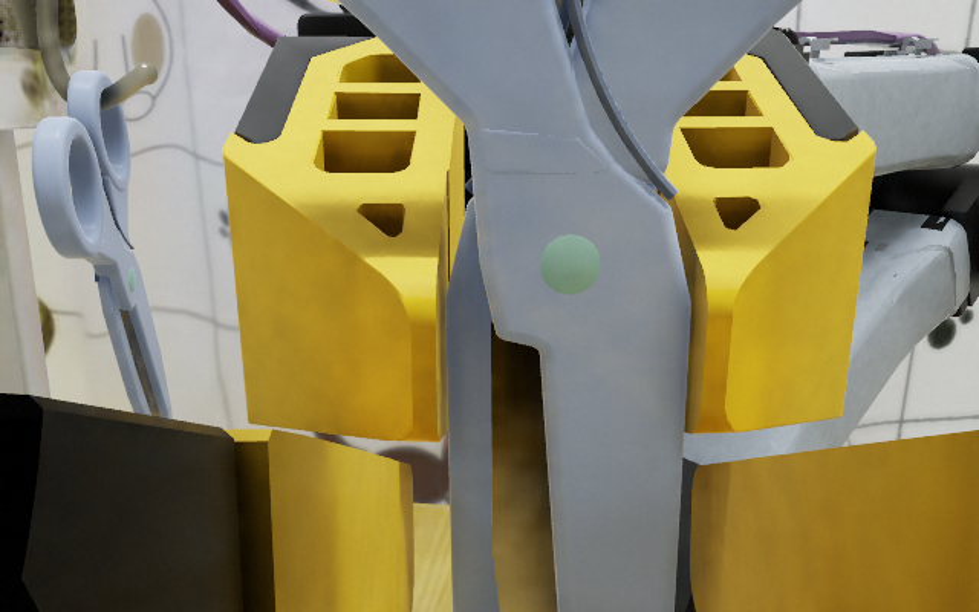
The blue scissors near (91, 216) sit 21.9 centimeters from the camera.
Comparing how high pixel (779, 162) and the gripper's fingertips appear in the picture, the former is higher.
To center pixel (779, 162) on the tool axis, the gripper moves 2.6 centimeters to the right and 3.8 centimeters up.
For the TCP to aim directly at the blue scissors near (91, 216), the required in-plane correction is 11.7 centimeters to the left and 2.4 centimeters up.
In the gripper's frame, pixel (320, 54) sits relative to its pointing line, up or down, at 5.3 centimeters up.
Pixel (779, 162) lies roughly 4.7 centimeters from the fingertips.
